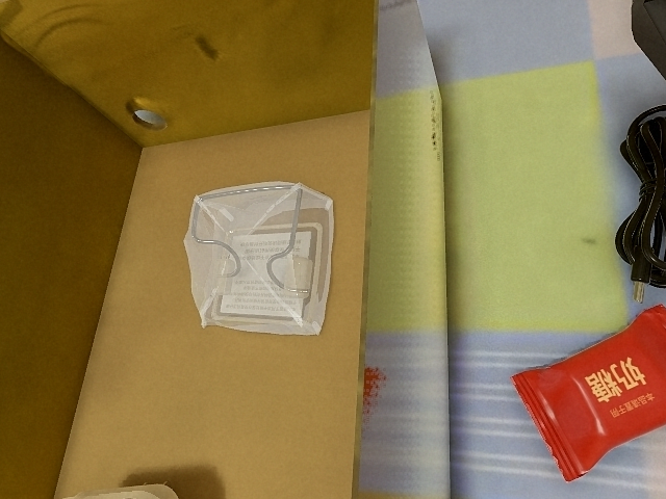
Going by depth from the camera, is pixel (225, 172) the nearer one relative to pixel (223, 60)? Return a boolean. false
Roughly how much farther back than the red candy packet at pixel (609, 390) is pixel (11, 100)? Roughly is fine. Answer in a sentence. Pixel (11, 100) sits deeper in the scene than the red candy packet at pixel (609, 390), by 7 cm.
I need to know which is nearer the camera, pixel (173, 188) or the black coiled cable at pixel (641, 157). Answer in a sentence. Of pixel (173, 188) and the black coiled cable at pixel (641, 157), nearest the camera position is the black coiled cable at pixel (641, 157).
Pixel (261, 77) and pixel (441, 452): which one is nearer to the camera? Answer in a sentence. Of the two, pixel (261, 77) and pixel (441, 452), the one nearest the camera is pixel (441, 452).
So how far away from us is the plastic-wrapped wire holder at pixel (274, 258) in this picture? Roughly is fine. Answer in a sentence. The distance from the camera to the plastic-wrapped wire holder at pixel (274, 258) is 24 cm.
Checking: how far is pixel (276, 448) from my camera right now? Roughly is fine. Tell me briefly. Looking through the camera, pixel (276, 448) is about 24 cm away.
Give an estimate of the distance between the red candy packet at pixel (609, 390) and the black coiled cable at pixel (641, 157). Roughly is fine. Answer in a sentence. The distance separating the red candy packet at pixel (609, 390) and the black coiled cable at pixel (641, 157) is roughly 11 cm.
